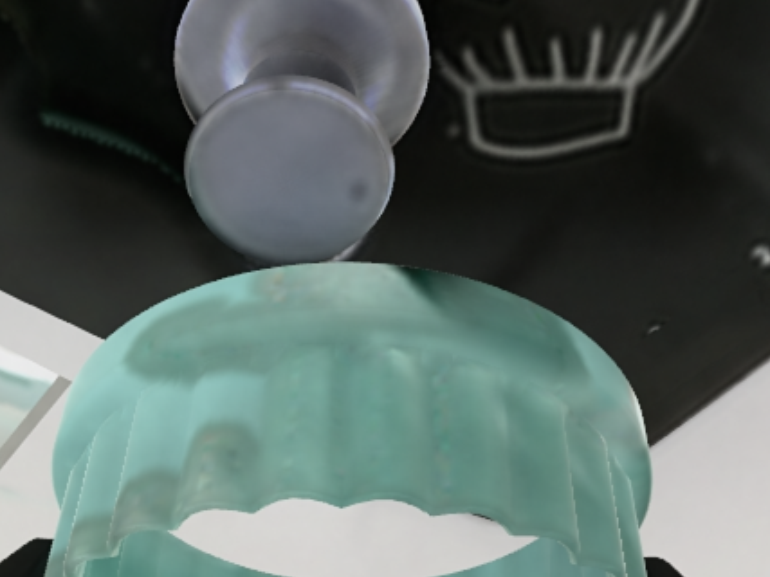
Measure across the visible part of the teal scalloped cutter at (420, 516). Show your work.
Real size ≈ 5.6 cm
Endpoints: (59, 516), (645, 516)
Size in pixels = 645 − 59 = 586 px
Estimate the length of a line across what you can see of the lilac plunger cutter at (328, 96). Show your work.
Real size ≈ 3.3 cm
Endpoints: (180, 96), (423, 96)
Size in pixels = 423 − 180 = 243 px
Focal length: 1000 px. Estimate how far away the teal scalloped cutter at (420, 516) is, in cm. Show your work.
Depth = focal length × real size ÷ size in pixels = 1000 × 5.6 ÷ 586 = 9.6 cm
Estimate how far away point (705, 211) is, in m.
0.168
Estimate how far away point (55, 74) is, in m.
0.150
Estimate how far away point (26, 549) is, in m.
0.100
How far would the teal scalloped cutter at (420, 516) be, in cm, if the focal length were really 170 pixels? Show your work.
Depth = focal length × real size ÷ size in pixels = 170 × 5.6 ÷ 586 = 1.6 cm
